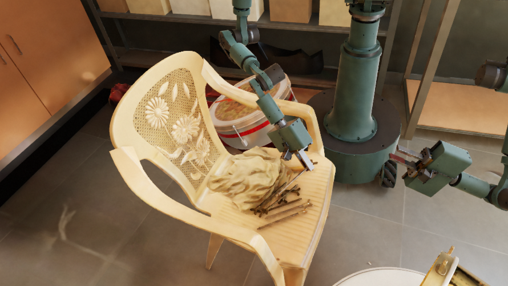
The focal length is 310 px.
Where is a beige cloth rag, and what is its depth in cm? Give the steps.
Location: (246, 178)
Opposite edges: (228, 199), (279, 157)
Size in pixels = sqrt((279 - 228)^2 + (199 - 157)^2) = 66 px
True size: about 22.8 cm
Depth = focal length * true size / size in pixels = 310 * 22.8 / 66 = 107.1 cm
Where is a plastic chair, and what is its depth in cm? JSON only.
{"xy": [274, 247], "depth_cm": 90.5}
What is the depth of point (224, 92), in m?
1.11
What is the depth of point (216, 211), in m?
1.01
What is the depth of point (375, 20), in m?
1.09
